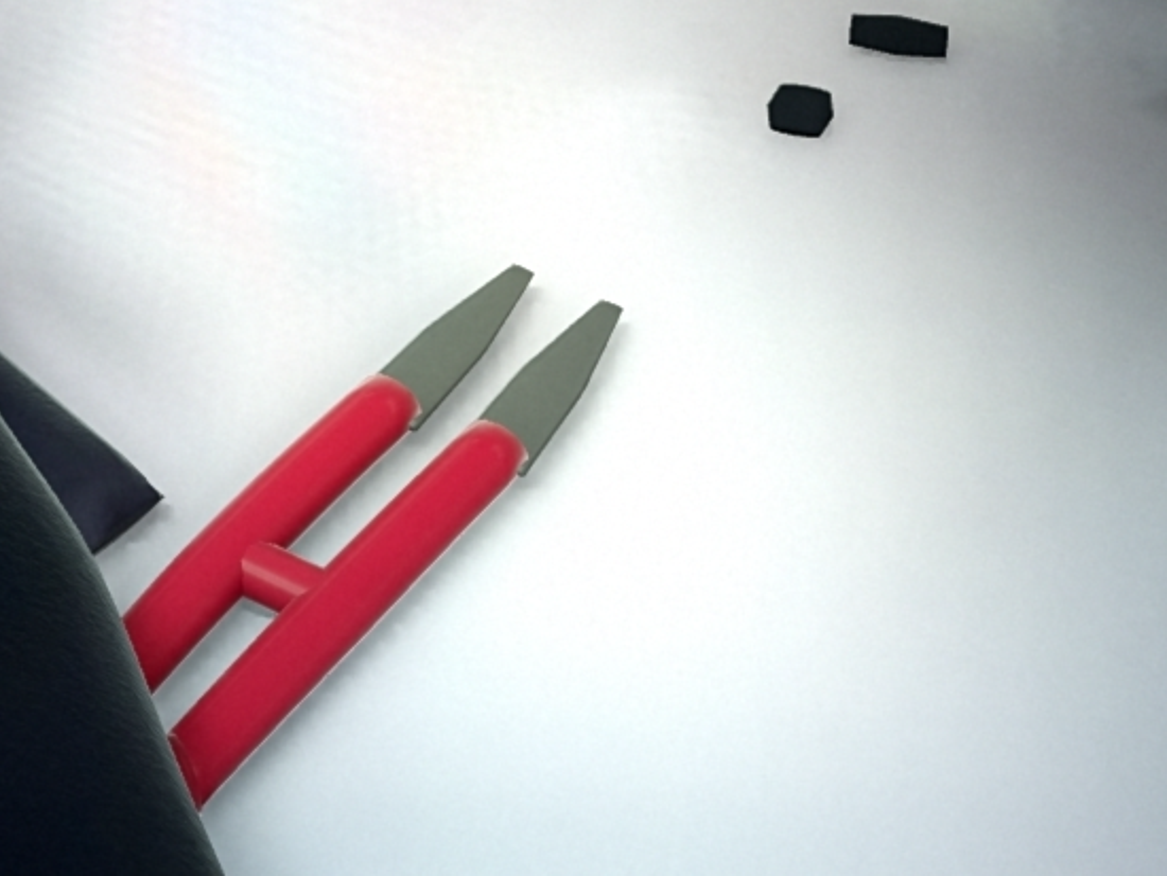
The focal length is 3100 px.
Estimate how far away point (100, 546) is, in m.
0.423
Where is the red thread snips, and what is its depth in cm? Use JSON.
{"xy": [259, 537], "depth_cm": 41.9}
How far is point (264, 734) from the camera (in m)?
0.396
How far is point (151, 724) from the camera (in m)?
0.364
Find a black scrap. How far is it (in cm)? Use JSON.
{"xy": [921, 37], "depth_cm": 51.9}
